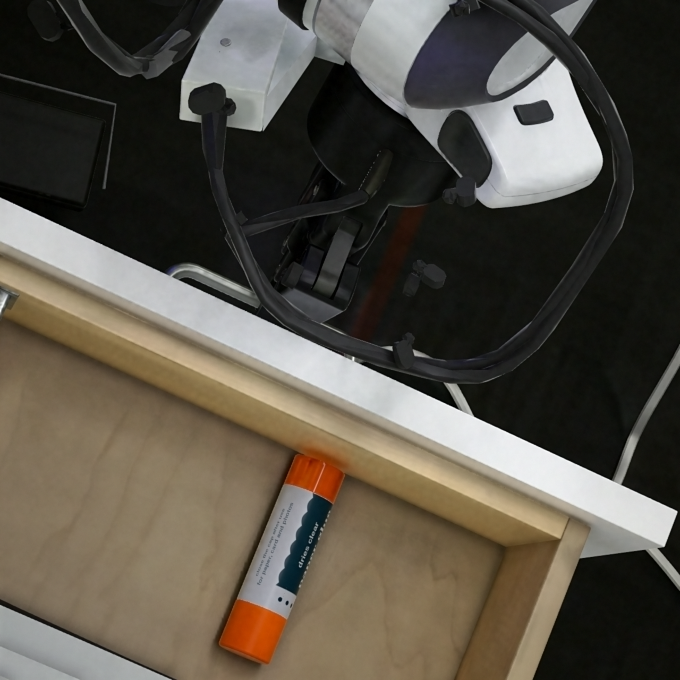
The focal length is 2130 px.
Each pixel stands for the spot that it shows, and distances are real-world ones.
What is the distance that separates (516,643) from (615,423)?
0.884 metres

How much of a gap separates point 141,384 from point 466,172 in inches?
9.73

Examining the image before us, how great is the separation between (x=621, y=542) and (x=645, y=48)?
38.68 inches

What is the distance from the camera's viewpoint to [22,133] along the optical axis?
1.711m

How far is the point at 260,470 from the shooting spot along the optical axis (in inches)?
42.57

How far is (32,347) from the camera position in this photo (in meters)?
1.062

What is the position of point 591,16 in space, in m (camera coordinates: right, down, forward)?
(0.228, -0.293, 1.937)

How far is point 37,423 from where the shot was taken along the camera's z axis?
1058 millimetres

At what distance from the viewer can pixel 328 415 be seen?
1.008 meters

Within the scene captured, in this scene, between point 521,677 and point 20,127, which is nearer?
point 521,677

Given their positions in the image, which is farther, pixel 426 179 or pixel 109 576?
pixel 109 576

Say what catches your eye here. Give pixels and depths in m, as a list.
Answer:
- glue stick (306, 517): 1.056 m

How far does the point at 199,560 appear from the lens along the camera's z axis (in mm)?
1067

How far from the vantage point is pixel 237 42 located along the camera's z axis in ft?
2.978

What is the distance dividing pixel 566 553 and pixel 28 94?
91.4 centimetres

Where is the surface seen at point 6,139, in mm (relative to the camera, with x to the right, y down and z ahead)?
(-267, -160, 1707)

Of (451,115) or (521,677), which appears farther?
(521,677)

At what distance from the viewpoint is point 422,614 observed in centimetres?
109.1
